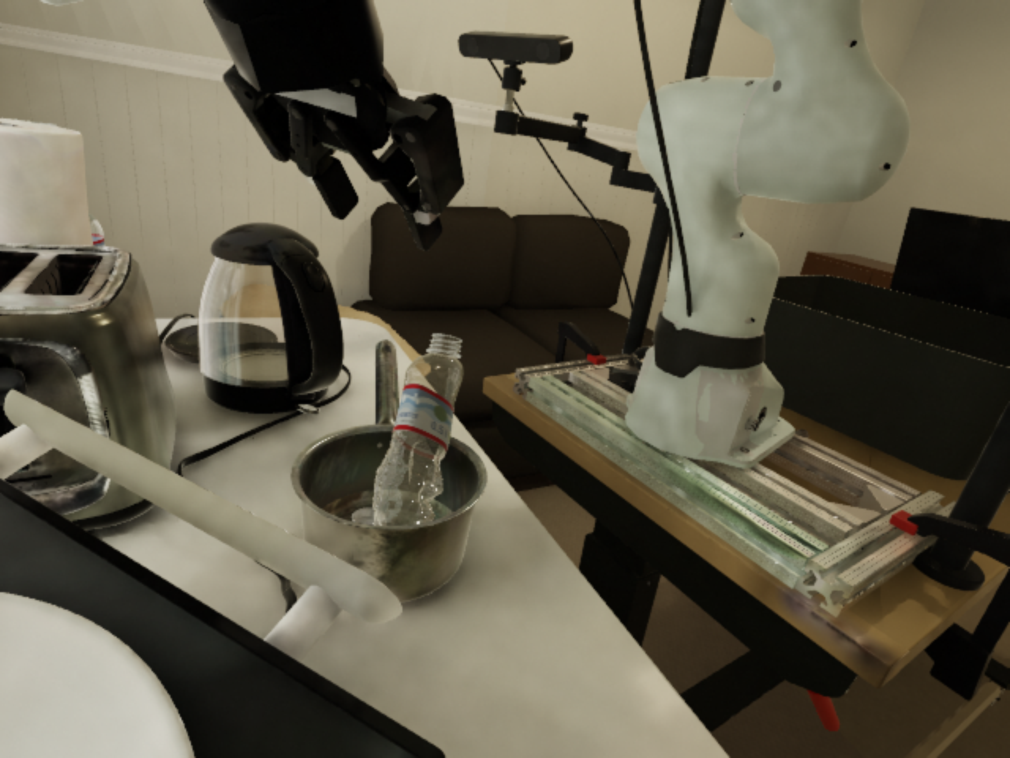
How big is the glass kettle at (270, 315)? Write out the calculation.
Real span ≈ 22.0 cm
Endpoints: (270, 223), (270, 413)
Apparent span = 413 - 223 = 190 px
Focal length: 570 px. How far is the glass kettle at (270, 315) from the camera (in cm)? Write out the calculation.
Distance = focal length * real span / apparent span = 570 * 22.0 / 190 = 66.0 cm
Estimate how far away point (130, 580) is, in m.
0.165
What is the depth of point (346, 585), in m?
0.170
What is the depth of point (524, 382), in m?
0.836
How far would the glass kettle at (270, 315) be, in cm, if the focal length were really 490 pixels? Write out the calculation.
Distance = focal length * real span / apparent span = 490 * 22.0 / 190 = 56.7 cm
